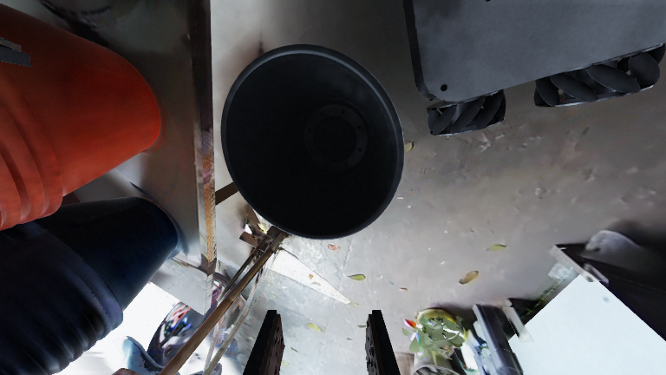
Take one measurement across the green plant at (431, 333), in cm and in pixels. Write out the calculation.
Physical size ≈ 31.1 cm
Edge pixels: (403, 333), (463, 335)
Apparent size = √((463 − 403)² + (335 − 333)²) = 60 px
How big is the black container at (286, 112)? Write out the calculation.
Physical size ≈ 29.1 cm
Edge pixels: (241, 71), (383, 212)
Apparent size = √((383 − 241)² + (212 − 71)²) = 200 px
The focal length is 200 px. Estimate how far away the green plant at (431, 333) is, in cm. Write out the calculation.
Depth = focal length × physical size / apparent size = 200 × 31.1 / 60 = 103.7 cm
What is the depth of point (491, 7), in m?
0.33
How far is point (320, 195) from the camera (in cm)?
44.7
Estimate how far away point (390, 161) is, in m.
0.29
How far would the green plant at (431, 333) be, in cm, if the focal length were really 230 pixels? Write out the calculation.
Depth = focal length × physical size / apparent size = 230 × 31.1 / 60 = 119.2 cm
